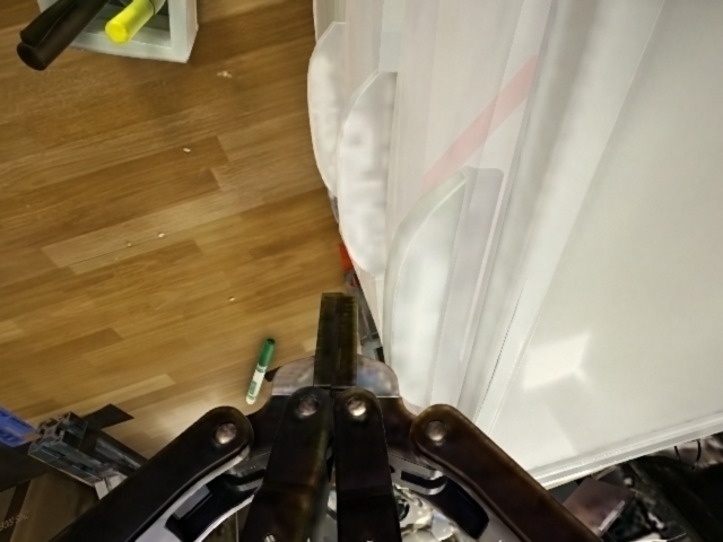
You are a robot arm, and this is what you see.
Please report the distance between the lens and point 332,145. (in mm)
243 mm
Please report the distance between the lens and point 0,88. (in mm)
290 mm
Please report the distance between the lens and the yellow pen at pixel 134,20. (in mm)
185 mm
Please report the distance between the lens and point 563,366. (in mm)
139 mm
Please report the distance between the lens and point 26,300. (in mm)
407 mm
